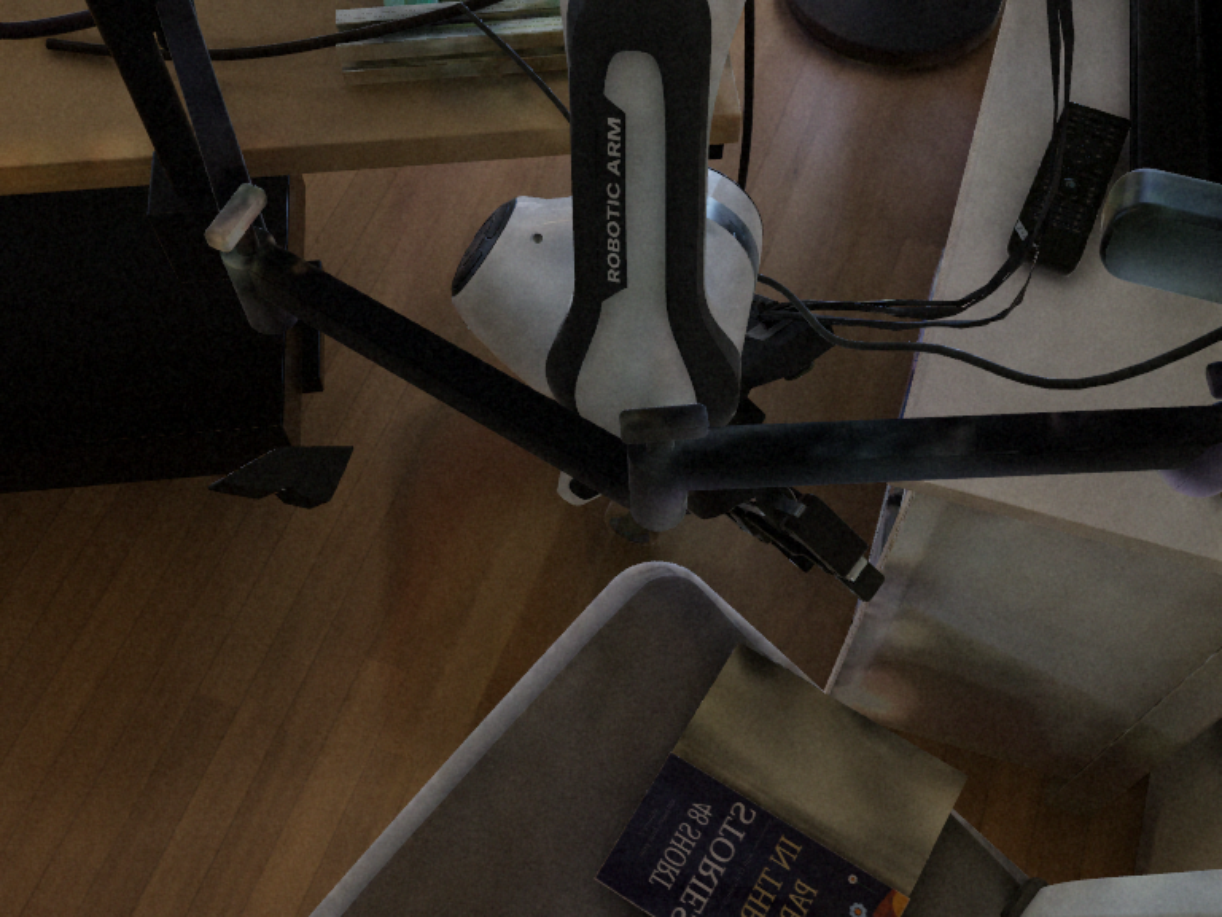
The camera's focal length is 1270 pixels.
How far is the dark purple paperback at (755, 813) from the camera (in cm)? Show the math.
Actual span ≈ 18.9 cm
Edges: (665, 761), (908, 903)
Apparent span = √((908 − 665)² + (903 − 761)²) = 281 px
Distance = focal length × actual span ÷ apparent span = 1270 × 18.9 ÷ 281 = 85.4 cm
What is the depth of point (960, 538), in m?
0.97
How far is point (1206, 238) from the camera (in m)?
0.42
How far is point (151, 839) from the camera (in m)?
1.40
